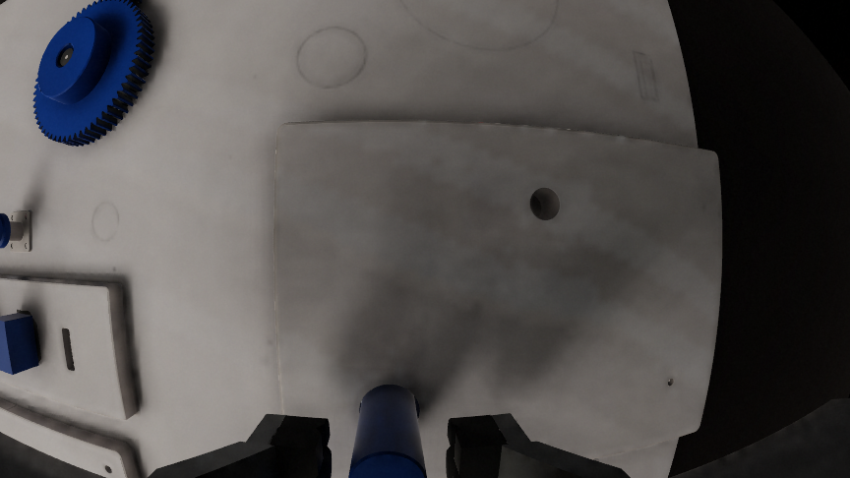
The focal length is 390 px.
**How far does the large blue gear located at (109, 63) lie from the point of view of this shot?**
4.0 in.

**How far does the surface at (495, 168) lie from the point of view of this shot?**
4.0 in.

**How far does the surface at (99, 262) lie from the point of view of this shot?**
4.5 in.

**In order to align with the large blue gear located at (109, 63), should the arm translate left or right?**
Left.

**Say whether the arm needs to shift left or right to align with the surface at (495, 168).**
Right.

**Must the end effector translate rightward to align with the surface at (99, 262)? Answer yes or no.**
No.

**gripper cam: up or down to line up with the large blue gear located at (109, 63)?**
Up.

